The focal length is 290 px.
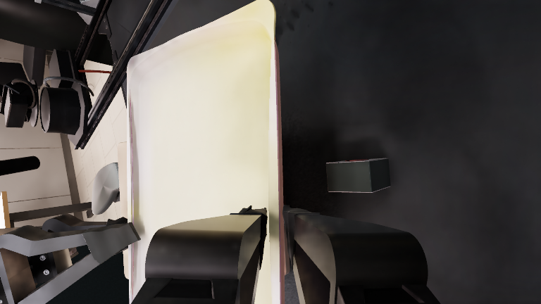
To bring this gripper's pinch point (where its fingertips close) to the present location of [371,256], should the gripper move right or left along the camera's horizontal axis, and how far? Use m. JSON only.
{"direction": "right", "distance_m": 0.019}

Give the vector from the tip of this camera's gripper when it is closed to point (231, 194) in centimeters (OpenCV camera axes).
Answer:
(-2.4, -0.5, 2.3)

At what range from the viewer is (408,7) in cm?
21.8

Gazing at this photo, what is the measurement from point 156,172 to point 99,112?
0.520 metres

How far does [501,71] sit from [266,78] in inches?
5.96

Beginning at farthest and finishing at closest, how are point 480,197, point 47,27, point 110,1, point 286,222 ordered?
point 47,27 > point 110,1 > point 480,197 > point 286,222

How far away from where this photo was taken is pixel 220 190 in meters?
0.171

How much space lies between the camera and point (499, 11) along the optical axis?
183 mm

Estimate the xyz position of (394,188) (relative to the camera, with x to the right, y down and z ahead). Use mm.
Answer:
(97, 28, 230)

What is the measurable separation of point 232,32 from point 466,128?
164 millimetres

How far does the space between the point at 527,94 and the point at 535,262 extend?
10.1 centimetres

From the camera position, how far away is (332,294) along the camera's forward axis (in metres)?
0.063

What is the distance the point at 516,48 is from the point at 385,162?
0.344 ft

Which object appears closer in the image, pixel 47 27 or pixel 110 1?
pixel 110 1

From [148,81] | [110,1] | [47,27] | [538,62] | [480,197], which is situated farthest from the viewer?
[47,27]

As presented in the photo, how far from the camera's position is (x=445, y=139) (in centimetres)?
20.5

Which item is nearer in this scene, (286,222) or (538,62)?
(286,222)

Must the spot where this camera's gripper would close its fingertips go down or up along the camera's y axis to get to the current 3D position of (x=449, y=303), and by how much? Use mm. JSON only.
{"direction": "down", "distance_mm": 78}

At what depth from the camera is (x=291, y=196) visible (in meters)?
0.299

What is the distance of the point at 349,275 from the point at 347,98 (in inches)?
8.32

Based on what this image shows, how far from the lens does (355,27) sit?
0.809ft

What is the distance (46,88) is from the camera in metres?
0.635

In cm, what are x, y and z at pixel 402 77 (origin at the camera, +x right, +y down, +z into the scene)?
(10.1, -5.7, 22.3)

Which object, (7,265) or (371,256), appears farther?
(7,265)

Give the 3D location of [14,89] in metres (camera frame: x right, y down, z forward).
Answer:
(-0.506, -0.125, 0.578)

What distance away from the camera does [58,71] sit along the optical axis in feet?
2.219

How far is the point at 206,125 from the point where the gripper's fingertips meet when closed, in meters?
0.072
